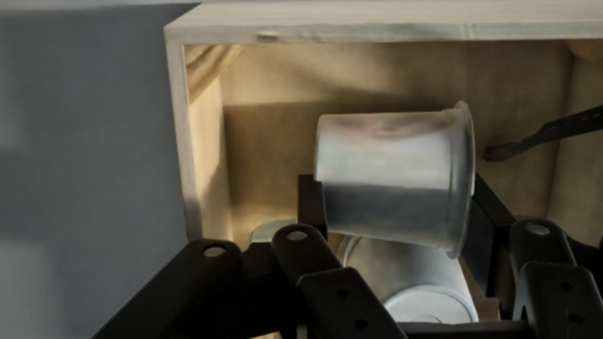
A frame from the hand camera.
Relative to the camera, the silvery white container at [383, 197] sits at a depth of 15.6 cm.
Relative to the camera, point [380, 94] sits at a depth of 19.1 cm.
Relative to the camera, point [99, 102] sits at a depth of 19.5 cm.
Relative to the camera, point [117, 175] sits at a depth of 20.6 cm.
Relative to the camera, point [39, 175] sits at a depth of 20.6 cm.
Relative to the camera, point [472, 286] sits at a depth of 22.3 cm.
